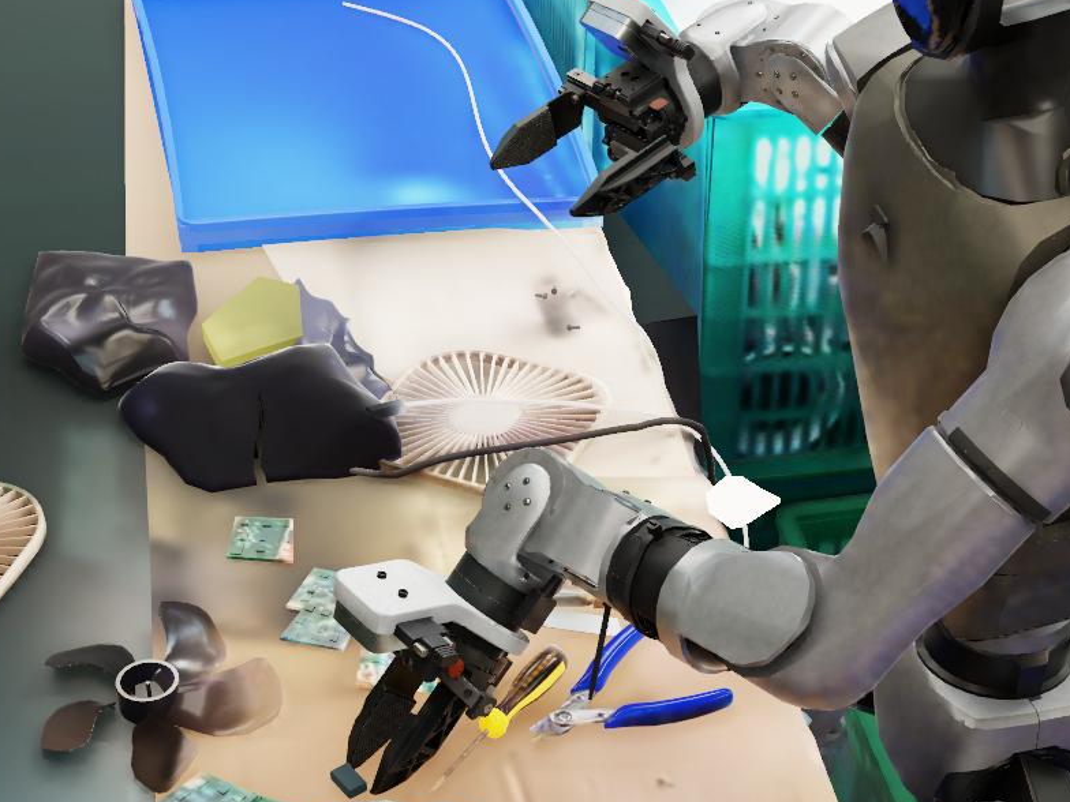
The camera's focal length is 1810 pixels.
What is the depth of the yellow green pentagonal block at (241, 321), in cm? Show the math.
True span ≈ 8.0 cm
Edge pixels: (203, 335), (299, 302)
Span in the image = √((299 − 203)² + (335 − 302)²) = 102 px
Distance = focal length × true span ÷ span in the image = 1810 × 8.0 ÷ 102 = 142.0 cm
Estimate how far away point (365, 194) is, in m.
1.523
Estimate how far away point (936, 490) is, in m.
0.788
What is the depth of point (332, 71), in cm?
170.6
